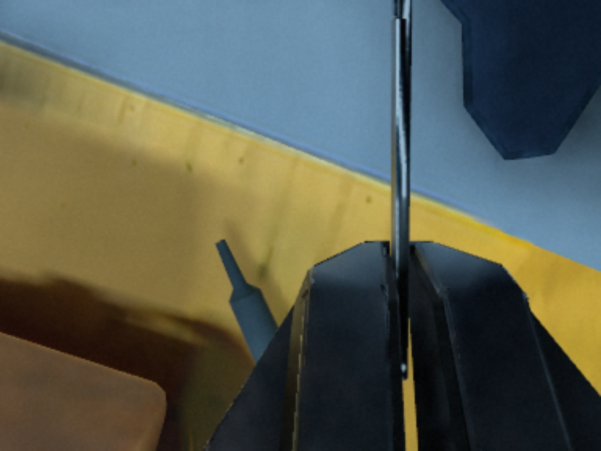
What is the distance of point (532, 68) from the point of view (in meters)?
0.149

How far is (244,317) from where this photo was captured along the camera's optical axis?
0.158 meters

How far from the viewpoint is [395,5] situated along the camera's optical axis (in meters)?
0.097

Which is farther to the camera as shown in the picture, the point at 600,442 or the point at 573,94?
the point at 573,94

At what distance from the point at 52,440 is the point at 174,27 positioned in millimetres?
74

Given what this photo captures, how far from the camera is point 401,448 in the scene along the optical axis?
62mm

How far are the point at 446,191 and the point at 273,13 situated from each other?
0.045 metres

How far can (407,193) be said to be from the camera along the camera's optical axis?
0.325 feet

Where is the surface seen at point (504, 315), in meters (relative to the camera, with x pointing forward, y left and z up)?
(0.073, -0.017, -0.008)

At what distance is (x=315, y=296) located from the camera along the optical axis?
0.077 m

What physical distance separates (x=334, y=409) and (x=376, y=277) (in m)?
0.021

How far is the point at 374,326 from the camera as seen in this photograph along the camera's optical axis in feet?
0.239

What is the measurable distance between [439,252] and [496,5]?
0.221 feet

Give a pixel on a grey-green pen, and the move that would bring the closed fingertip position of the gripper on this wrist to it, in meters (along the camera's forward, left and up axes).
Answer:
[259,321], offset (0.050, 0.020, -0.013)

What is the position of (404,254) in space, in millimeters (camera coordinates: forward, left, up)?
(100, -12, -3)

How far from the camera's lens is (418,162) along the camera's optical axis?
15.8cm

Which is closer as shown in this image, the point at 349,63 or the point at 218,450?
the point at 218,450

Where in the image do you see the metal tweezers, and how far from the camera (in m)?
(401, 77), 0.097 m

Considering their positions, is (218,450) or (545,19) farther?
(545,19)
